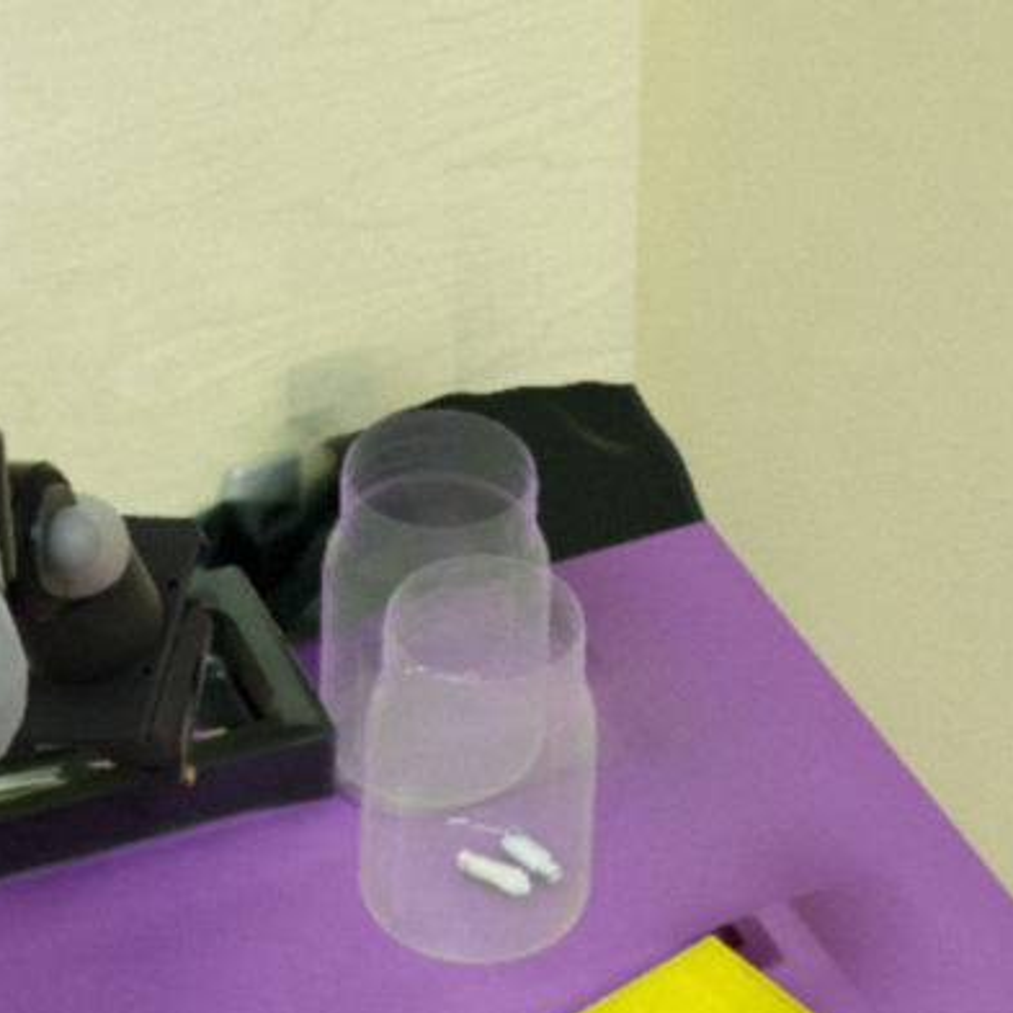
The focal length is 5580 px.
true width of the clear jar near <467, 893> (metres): 0.09
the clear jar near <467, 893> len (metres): 0.16
